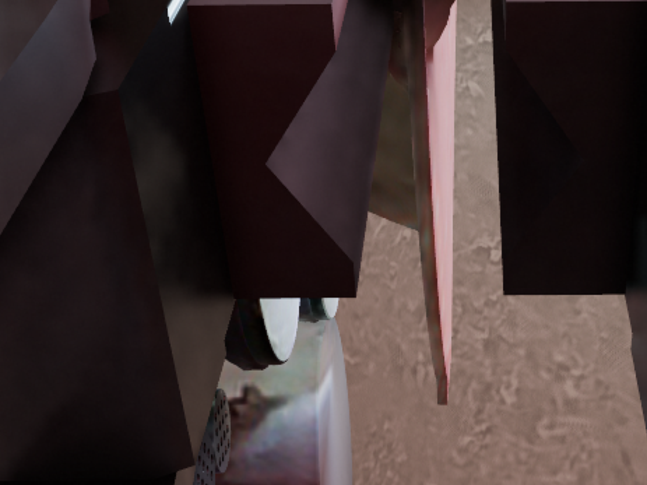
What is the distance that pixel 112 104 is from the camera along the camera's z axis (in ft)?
0.15

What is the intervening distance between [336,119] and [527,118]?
0.01 metres

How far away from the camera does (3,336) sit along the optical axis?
54 millimetres

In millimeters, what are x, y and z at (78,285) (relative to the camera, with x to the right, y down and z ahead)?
(-11, 2, 52)

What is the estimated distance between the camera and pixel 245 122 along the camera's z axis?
6.1 centimetres

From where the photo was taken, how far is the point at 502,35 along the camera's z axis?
8.9 centimetres

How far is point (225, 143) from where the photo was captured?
0.06 metres

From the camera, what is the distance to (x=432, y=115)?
114mm

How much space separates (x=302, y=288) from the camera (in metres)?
0.07

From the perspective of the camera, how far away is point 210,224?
6.3 centimetres

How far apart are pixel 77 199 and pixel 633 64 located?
2.9 centimetres

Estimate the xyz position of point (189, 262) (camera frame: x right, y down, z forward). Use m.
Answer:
(-0.007, 0.001, 0.058)

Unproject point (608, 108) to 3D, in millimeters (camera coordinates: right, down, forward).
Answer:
(16, -7, 59)

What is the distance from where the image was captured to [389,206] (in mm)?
343

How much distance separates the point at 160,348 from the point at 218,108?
0.01 m
